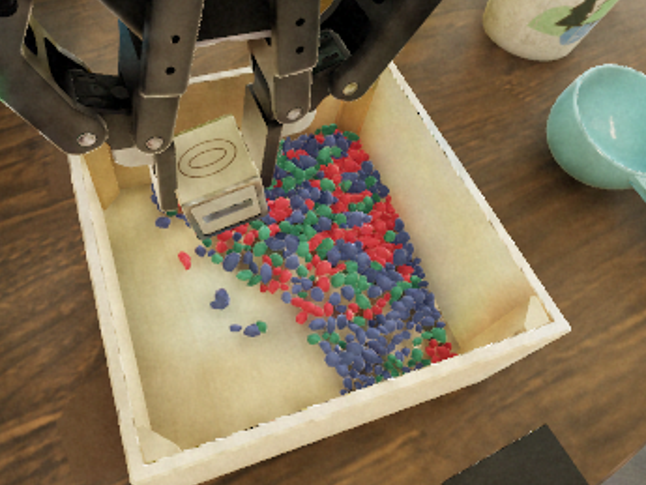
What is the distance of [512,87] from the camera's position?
0.309m

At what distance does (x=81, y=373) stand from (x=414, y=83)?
0.229 meters

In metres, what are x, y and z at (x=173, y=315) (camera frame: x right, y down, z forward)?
(-0.061, 0.029, 0.200)

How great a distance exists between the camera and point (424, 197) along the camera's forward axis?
0.695 feet

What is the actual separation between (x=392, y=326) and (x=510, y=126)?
0.145 meters

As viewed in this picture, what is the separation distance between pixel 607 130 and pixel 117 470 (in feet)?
0.931

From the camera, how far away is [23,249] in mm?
206

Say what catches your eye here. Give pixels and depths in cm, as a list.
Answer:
- teal measuring scoop (628, 115): 28.5 cm
- toy letter block (225, 171): 17.4 cm
- wooden box (161, 341): 19.5 cm

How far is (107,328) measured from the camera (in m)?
0.138

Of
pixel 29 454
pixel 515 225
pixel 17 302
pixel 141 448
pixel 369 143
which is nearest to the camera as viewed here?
pixel 141 448

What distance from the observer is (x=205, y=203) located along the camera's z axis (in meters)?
0.172

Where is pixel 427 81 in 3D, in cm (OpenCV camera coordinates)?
(5.8, -9.2, 30.0)

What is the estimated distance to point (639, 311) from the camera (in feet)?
0.818

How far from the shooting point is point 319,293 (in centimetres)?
21.3

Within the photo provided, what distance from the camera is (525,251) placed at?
254 mm

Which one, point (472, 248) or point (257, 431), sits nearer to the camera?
point (257, 431)

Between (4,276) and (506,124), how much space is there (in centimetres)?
26.2

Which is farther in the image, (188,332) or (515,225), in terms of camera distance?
(515,225)
